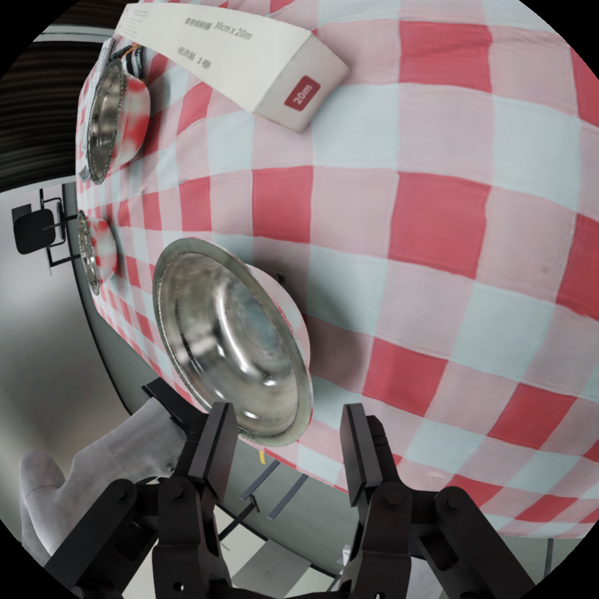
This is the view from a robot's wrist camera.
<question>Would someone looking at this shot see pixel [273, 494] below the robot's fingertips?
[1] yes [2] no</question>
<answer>1</answer>
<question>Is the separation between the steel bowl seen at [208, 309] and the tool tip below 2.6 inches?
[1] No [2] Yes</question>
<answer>1</answer>
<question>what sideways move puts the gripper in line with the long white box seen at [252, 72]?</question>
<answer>left by 0.5 inches</answer>
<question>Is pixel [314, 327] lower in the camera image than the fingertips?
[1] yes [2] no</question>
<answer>2</answer>
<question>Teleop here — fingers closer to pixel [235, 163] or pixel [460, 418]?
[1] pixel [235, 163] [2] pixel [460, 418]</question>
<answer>2</answer>
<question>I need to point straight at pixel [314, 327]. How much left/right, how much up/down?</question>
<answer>right by 0.5 inches; up by 0.5 inches</answer>
